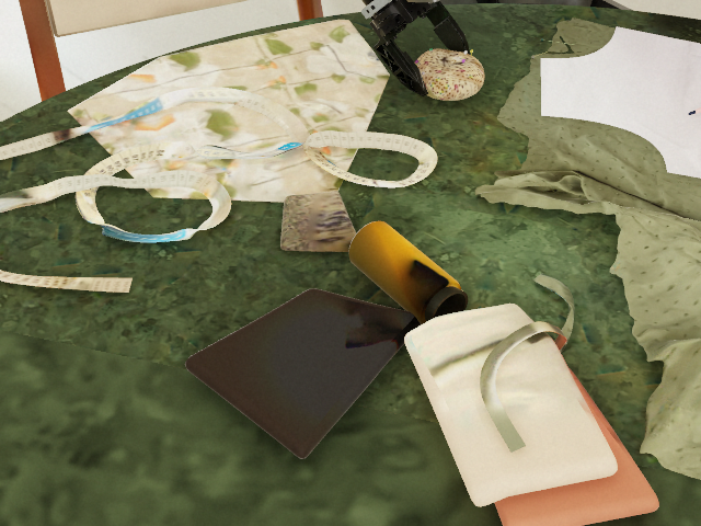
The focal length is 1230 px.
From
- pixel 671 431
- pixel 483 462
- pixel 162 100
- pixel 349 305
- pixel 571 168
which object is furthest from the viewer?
pixel 162 100

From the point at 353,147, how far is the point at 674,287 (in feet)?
1.221

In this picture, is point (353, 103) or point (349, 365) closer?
point (349, 365)

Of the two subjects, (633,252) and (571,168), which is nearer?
(633,252)

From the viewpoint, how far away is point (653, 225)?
118.4 centimetres

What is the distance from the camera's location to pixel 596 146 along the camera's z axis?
1.310m

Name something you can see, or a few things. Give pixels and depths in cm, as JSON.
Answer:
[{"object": "dark flat fabric", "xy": [321, 354], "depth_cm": 105.4}, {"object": "cream folded fabric", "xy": [454, 367], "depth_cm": 102.1}, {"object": "beige dotted pincushion", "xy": [439, 73], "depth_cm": 136.1}, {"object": "green fabric strip", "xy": [491, 397], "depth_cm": 99.1}, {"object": "olive green fabric", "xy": [582, 173], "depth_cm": 127.5}, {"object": "ochre thread spool", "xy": [390, 256], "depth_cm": 111.3}]

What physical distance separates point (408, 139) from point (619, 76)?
0.276m

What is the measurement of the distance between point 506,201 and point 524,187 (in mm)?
39

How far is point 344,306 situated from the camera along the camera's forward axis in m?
1.097

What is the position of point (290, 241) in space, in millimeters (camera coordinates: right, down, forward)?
(-58, -21, 1183)

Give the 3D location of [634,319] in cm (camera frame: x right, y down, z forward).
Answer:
(25.9, 5.1, 111.7)

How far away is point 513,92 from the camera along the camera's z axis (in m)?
1.384

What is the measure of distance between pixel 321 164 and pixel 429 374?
0.333m

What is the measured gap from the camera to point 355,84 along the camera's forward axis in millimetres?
1395

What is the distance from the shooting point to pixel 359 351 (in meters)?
1.062

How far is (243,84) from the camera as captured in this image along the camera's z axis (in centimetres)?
139.5

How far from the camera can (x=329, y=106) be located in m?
1.364
